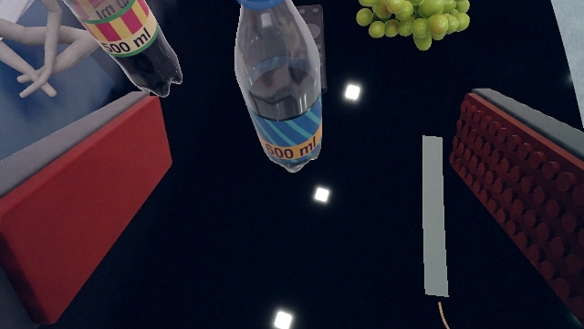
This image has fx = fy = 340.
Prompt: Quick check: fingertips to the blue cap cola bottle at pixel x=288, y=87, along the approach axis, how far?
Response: 4.9 inches

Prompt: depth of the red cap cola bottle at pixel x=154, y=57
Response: 14.6 inches

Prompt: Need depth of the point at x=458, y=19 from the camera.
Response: 15.3 inches

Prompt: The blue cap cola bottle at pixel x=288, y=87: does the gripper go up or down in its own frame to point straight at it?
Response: down

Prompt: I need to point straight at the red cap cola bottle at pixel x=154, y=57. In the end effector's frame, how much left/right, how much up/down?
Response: left by 6.4 inches, down by 1.3 inches

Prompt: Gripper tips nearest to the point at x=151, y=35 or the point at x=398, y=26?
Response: the point at x=151, y=35

